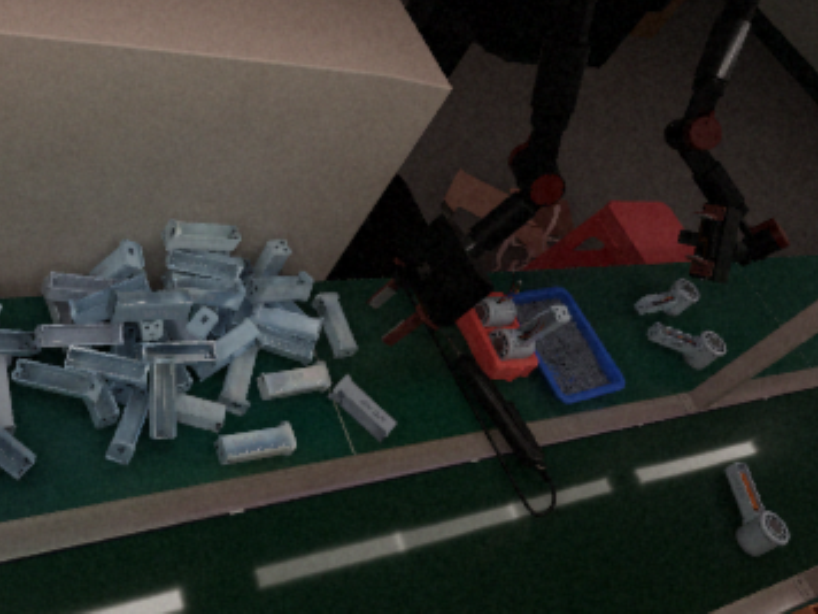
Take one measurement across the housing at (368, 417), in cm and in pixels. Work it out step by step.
Physical span ≈ 10.2 cm
Edge pixels: (337, 386), (385, 434)
Apparent span = sqrt((385 - 337)^2 + (434 - 386)^2) = 68 px
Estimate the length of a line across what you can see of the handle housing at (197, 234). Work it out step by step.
Physical span ≈ 10.7 cm
Edge pixels: (160, 234), (238, 234)
Apparent span = 238 - 160 = 78 px
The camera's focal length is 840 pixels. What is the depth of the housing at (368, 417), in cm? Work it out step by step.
Depth = focal length * physical span / apparent span = 840 * 10.2 / 68 = 126.0 cm
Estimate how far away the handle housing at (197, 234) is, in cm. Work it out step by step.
Depth = focal length * physical span / apparent span = 840 * 10.7 / 78 = 115.2 cm
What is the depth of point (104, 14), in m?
0.87
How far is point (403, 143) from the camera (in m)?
1.15
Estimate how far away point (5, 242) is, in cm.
103.6
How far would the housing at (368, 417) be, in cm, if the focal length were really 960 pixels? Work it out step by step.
Depth = focal length * physical span / apparent span = 960 * 10.2 / 68 = 144.0 cm
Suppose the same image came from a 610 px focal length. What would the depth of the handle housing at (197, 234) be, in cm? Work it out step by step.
Depth = focal length * physical span / apparent span = 610 * 10.7 / 78 = 83.7 cm
